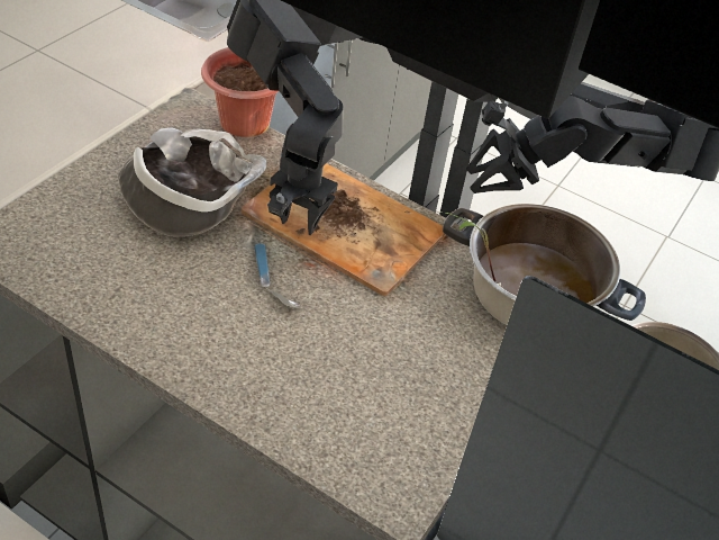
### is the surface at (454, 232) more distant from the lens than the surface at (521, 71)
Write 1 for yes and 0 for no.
1

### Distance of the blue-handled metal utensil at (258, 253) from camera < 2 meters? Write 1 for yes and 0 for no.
1

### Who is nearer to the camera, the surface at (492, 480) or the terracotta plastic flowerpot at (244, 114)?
the surface at (492, 480)

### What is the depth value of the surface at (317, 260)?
1.60 meters

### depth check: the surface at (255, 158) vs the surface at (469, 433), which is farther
the surface at (255, 158)

